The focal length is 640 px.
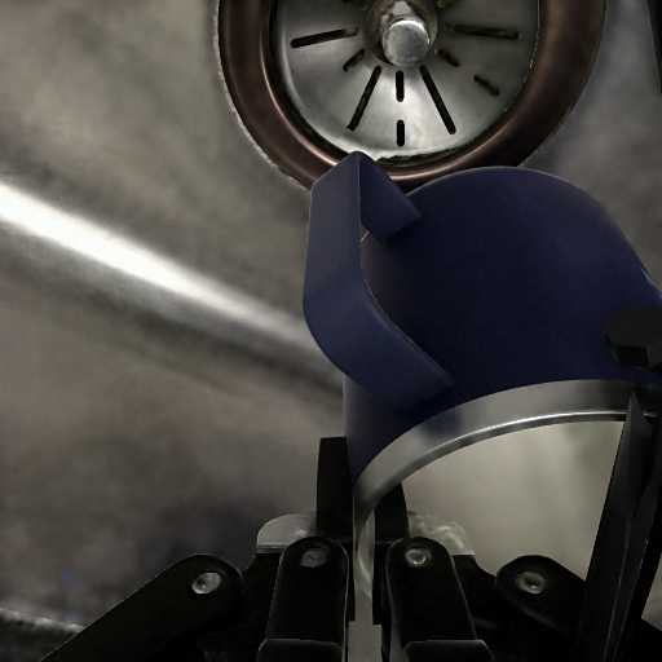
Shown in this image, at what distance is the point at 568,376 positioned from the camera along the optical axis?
0.11 meters

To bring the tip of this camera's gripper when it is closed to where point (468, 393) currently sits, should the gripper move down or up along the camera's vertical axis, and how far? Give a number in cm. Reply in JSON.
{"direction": "up", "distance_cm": 2.3}

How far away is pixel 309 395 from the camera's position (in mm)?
261

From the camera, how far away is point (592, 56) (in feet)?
0.64

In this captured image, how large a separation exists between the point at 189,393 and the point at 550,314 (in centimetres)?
14.2

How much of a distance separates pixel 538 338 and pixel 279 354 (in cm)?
14.9

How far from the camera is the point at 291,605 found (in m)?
0.10

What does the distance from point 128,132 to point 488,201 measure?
0.12 metres

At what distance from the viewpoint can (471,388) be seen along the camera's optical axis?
0.392 feet

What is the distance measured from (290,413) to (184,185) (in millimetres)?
95

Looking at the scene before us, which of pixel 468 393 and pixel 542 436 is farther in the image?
pixel 542 436

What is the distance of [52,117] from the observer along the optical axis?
206 millimetres

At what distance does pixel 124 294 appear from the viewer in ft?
0.77

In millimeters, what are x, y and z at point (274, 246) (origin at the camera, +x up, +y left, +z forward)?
(32, 21, 241)

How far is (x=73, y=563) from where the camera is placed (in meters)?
0.17

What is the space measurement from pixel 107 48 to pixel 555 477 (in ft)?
0.62

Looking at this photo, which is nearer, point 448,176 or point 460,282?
point 460,282

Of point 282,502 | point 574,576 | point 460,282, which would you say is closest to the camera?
point 574,576

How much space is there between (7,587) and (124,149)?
137 millimetres

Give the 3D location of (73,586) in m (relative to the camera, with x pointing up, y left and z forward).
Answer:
(-0.068, 0.069, 0.170)

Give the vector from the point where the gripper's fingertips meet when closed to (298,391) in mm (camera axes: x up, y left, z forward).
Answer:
(11, 20, 101)

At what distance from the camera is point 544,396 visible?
0.11 meters

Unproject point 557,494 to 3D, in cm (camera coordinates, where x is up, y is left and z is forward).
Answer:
(-4.9, -6.8, 19.1)

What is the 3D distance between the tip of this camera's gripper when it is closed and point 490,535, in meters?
0.06

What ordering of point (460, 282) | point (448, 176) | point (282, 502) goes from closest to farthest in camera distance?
1. point (460, 282)
2. point (448, 176)
3. point (282, 502)

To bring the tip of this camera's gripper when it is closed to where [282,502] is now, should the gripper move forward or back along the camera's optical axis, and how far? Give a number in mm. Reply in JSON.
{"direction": "forward", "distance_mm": 65}

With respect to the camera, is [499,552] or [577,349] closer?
[577,349]
